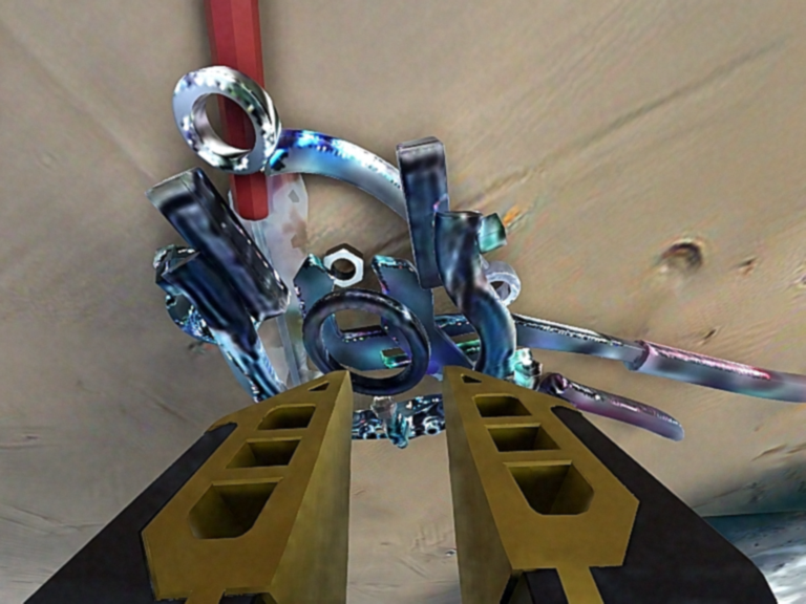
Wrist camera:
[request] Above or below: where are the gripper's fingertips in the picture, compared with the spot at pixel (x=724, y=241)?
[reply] below
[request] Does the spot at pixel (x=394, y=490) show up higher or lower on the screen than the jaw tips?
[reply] lower
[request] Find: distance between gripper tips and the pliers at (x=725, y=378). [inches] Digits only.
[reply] 5.8
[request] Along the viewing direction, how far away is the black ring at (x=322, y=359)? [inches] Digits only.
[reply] 4.5
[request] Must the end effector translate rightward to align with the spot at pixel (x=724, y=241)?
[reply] yes
